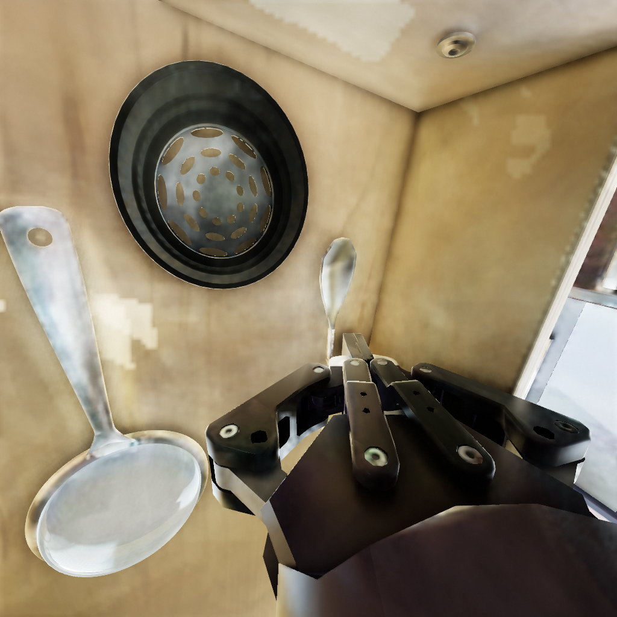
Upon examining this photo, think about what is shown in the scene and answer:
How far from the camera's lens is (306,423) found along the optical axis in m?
0.119

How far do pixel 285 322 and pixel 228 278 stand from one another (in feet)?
0.163

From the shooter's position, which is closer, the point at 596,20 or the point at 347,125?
the point at 596,20

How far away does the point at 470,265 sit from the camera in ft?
0.395

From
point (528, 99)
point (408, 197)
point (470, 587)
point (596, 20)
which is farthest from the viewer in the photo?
point (408, 197)

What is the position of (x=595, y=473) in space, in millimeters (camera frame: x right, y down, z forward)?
(1024, 589, 941)

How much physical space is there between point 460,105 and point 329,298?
10.9cm

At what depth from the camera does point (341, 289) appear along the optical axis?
0.503 feet

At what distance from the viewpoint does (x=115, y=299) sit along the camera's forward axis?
0.106 metres

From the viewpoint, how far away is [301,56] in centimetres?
10.4

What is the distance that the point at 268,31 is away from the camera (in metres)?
0.092

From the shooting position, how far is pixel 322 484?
0.069 metres

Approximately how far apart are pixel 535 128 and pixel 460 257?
0.052 m

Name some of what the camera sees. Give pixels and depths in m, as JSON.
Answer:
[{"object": "black basket", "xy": [158, 125], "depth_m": 0.085}, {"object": "bar spoon", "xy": [343, 256], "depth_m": 0.144}]

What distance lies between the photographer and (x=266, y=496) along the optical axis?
0.072m

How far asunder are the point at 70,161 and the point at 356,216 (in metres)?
0.119

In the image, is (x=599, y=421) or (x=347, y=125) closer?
(x=347, y=125)

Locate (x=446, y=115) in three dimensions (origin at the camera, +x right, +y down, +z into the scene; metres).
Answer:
(0.066, -0.093, 0.126)
